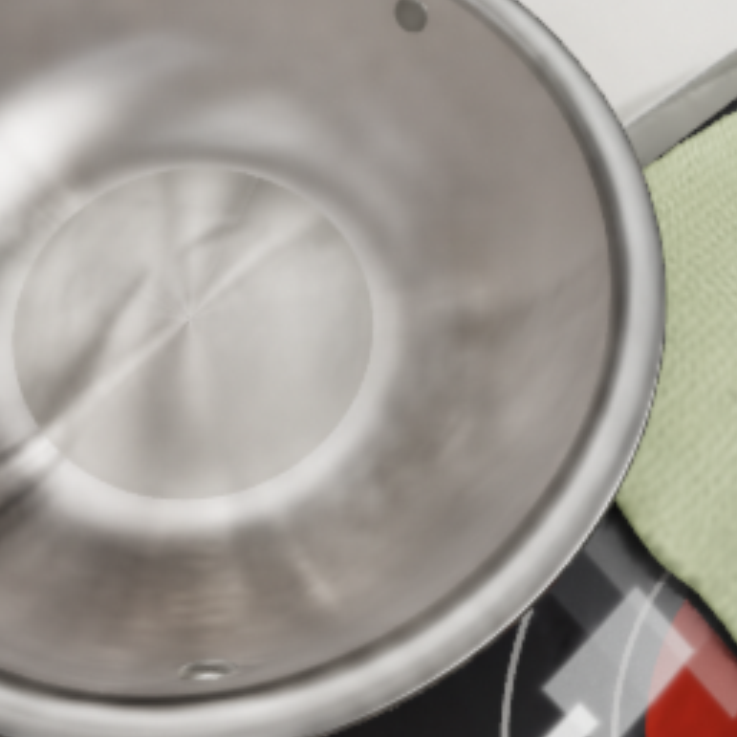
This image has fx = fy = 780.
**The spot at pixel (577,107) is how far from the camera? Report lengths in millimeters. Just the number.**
81

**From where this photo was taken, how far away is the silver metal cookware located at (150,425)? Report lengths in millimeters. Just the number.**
90

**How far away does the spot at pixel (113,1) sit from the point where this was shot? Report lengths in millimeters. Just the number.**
95

